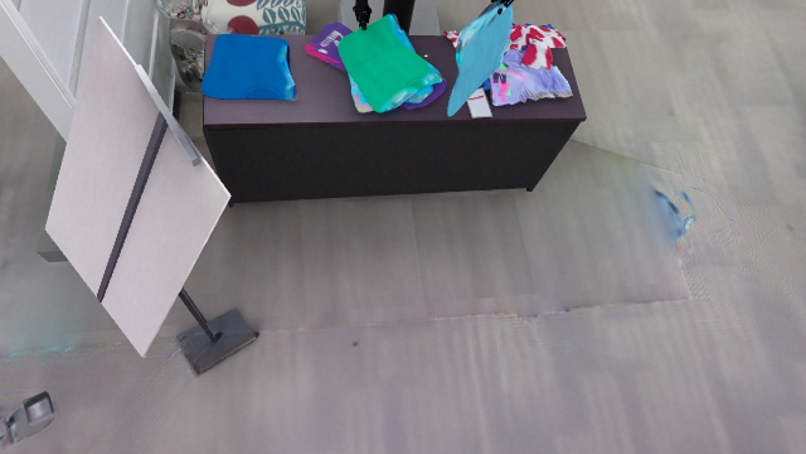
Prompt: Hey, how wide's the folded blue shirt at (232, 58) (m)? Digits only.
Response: 0.28

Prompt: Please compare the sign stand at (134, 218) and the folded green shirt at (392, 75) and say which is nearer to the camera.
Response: sign stand

